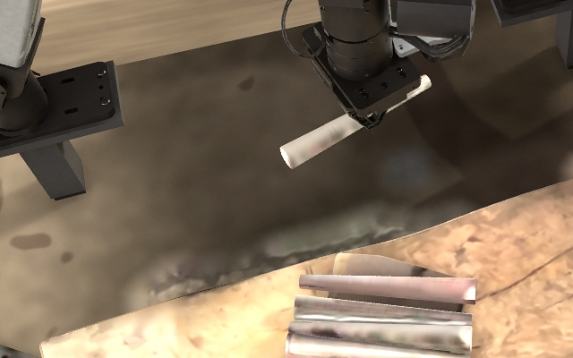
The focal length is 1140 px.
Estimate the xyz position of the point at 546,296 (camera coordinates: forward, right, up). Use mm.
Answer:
(1036, 237, -107)

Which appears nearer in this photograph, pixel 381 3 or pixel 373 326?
pixel 381 3

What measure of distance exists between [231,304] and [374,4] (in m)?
0.33

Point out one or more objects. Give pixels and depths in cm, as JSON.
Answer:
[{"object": "pale pink tapered rod", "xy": [466, 296], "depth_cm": 100.5}]

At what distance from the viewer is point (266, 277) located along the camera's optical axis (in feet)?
3.56

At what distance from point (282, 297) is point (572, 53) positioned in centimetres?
47.1

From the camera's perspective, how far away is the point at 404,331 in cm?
99.8

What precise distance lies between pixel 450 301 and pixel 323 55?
24.6 cm

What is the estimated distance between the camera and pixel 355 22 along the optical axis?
3.001 feet

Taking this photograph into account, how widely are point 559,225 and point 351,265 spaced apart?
19.8cm

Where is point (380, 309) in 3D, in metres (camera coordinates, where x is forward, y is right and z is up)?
(1.013, 0.083, -0.116)

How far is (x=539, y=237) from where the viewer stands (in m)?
1.06

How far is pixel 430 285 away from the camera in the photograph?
1014mm

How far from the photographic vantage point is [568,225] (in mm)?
1063

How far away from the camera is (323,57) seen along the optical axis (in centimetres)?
100.2

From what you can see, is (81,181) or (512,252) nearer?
(512,252)

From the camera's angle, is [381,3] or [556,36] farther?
[556,36]

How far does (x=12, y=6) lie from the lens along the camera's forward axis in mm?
1002
